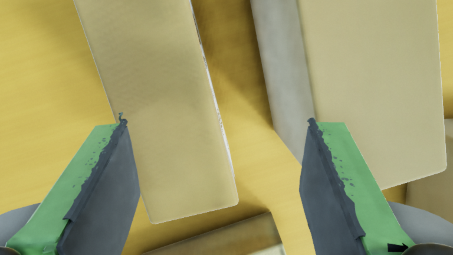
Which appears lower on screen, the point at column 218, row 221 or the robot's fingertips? The point at column 218, row 221 is lower in the camera image.
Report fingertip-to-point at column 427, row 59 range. I'd put it at 90 millimeters.
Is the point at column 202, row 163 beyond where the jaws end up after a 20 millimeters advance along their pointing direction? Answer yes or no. yes
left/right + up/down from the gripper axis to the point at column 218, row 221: Translate 5 millimeters to the left and 156 millimeters down.
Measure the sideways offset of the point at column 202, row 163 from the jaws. That's 8 millimeters to the left.
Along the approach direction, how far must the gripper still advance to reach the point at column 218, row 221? Approx. 116 millimeters.
